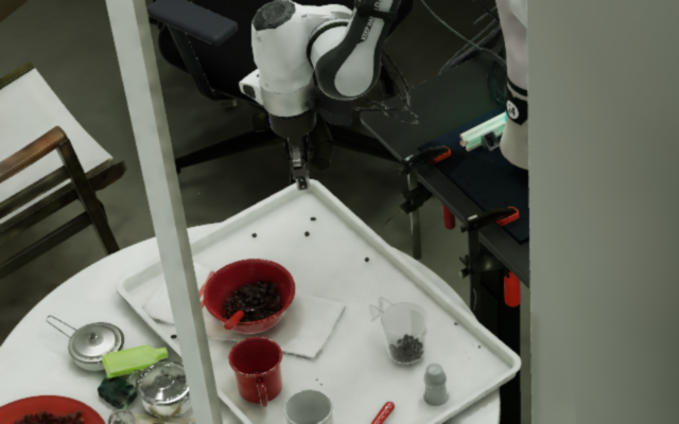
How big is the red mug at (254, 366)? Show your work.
Real size ≈ 11.4 cm
Opposite edges: (254, 337), (256, 403)
Size in pixels = √((256 - 254)² + (403 - 337)²) = 66 px
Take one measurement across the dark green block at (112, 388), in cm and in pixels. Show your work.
Real size ≈ 6.7 cm
Opposite edges: (101, 382), (132, 401)
Size in pixels = √((132 - 101)² + (401 - 382)²) = 36 px
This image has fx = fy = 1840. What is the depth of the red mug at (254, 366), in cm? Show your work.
Depth = focal length × real size / size in pixels = 1840 × 11.4 / 66 = 317.8 cm
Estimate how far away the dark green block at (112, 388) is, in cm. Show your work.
Depth = focal length × real size / size in pixels = 1840 × 6.7 / 36 = 342.4 cm
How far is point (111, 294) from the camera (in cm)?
337.8
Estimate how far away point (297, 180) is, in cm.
308.9
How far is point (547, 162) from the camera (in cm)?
156.0
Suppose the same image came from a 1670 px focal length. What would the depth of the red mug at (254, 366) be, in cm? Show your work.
Depth = focal length × real size / size in pixels = 1670 × 11.4 / 66 = 288.5 cm
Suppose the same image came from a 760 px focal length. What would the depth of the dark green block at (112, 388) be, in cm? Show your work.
Depth = focal length × real size / size in pixels = 760 × 6.7 / 36 = 141.4 cm
